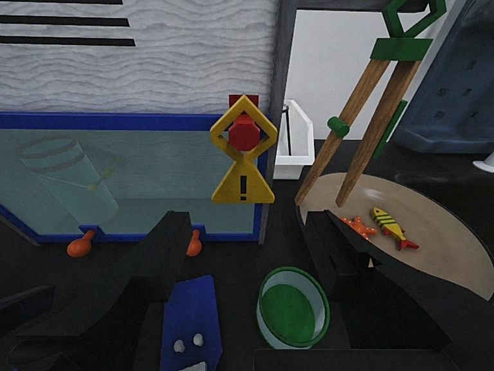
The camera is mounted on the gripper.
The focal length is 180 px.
Which way must you shift to be aligned with the fish at x=383, y=218: left or right? -> right
Can you tell me the distance from the gripper's fingers to the round jar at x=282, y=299? In m, please. -> 0.15
how should the end effector move to reach the sign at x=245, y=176, relative to itself
In m, please. -> left 0.00, up 0.01 and forward 0.05
Which way, and how far, should the hand shift sideways to be centered on the spot at x=347, y=179? In m, please. -> right 0.10
The spot at x=377, y=0: left or right of the hand? -> right
My fingers vs the spot at x=20, y=282: how far apart, left to right? In m, please. -> left 0.28
How far in front of the end effector tip, along its axis, is the fish at x=383, y=218? In m, please. -> 0.12
